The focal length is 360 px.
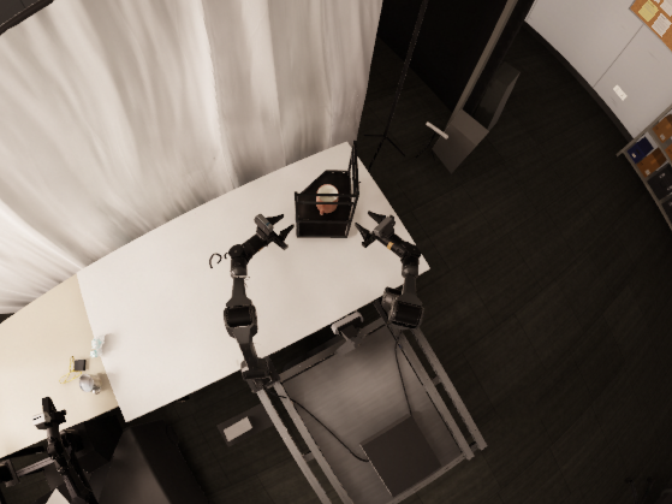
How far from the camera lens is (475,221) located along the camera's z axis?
8.196 feet

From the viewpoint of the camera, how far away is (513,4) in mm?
1544

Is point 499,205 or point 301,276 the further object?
point 499,205

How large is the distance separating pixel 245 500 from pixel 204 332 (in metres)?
1.232

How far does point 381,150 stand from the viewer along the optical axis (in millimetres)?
2636

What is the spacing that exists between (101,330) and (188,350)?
1.436 ft

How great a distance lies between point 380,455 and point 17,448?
1.747m

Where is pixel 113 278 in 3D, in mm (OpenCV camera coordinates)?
(-1008, 115, 1411)

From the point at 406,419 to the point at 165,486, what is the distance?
1.221 metres

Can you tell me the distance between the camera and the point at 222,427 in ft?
4.535

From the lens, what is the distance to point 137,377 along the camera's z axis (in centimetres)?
128.1

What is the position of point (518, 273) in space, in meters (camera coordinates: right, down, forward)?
(1.335, 0.151, 2.391)

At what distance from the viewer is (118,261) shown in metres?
1.439

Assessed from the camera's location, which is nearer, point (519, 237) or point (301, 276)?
point (301, 276)

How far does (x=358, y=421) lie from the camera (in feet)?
4.340

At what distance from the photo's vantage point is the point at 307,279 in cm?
148.4

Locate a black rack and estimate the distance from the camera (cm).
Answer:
(331, 226), 155.8 cm

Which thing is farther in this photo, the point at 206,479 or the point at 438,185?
the point at 438,185
